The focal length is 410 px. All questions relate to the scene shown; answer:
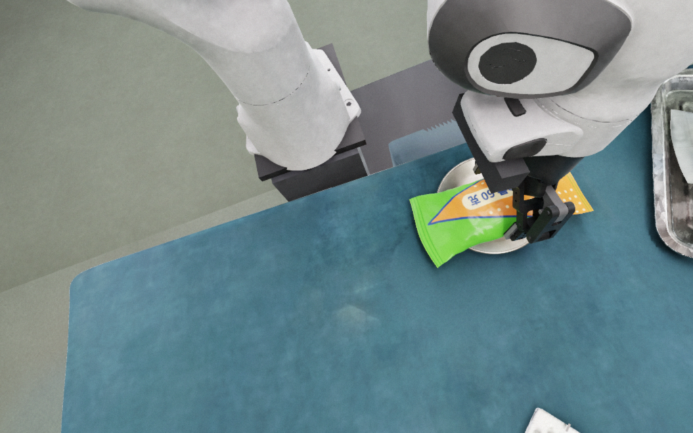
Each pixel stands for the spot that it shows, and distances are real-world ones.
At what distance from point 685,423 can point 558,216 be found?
0.826 ft

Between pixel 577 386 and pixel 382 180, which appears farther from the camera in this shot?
pixel 382 180

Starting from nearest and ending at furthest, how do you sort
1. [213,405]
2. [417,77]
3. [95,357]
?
[213,405]
[95,357]
[417,77]

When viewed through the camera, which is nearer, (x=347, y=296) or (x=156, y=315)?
(x=347, y=296)

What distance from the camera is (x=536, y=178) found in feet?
1.28

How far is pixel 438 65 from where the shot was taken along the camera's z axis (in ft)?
0.89

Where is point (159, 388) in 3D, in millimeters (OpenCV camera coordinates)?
(-249, 230, 543)

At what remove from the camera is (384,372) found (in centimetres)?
48.8

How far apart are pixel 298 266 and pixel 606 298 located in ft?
1.23

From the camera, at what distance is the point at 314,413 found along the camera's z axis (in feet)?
1.60

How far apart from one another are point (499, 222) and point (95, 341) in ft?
1.90

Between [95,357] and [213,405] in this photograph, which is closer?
[213,405]

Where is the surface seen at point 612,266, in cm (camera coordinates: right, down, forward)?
(31.0, 5.8, 47.4)

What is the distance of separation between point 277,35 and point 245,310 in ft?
1.15

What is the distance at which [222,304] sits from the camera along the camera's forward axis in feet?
1.86

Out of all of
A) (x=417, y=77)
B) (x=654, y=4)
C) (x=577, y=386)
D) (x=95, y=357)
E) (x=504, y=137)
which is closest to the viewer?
(x=654, y=4)

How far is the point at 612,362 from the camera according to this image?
1.445 feet

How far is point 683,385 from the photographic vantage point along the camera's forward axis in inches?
16.51

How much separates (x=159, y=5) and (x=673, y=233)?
0.59m

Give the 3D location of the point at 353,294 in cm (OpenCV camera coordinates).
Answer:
(0.9, 10.2, 53.1)

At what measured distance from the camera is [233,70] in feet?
1.43

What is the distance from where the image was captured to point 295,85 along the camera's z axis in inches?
19.00

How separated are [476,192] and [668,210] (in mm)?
214
